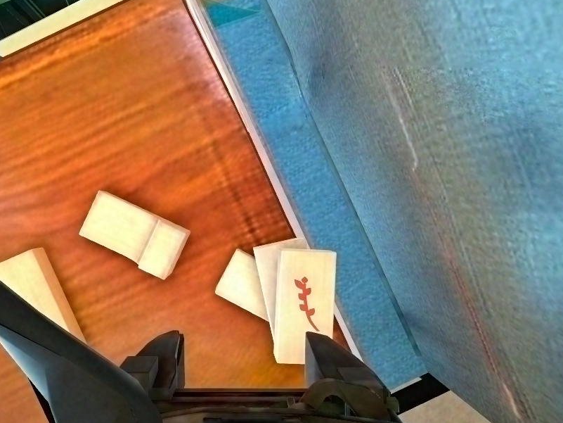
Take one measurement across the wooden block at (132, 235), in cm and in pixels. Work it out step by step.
Physical size ≈ 3.0 cm
Edge pixels: (124, 255), (145, 209)
Size in the image = sqrt((145 - 124)^2 + (255 - 209)^2) = 51 px
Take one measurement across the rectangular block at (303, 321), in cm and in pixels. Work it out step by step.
Physical size ≈ 6.1 cm
Edge pixels: (302, 363), (307, 249)
Size in the image = sqrt((307 - 302)^2 + (363 - 249)^2) = 114 px
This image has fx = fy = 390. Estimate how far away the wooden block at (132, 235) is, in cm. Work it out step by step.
Distance from the camera = focal length * physical size / size in the image = 390 * 3.0 / 51 = 22.9 cm
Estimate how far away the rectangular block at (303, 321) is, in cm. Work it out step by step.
Distance from the camera = focal length * physical size / size in the image = 390 * 6.1 / 114 = 20.9 cm
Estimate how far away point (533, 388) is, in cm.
30.9
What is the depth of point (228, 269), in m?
0.233
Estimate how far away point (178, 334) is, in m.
0.167
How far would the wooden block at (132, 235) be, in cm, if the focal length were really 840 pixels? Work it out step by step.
Distance from the camera = focal length * physical size / size in the image = 840 * 3.0 / 51 = 49.4 cm
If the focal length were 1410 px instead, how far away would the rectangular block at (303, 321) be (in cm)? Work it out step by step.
Distance from the camera = focal length * physical size / size in the image = 1410 * 6.1 / 114 = 75.4 cm
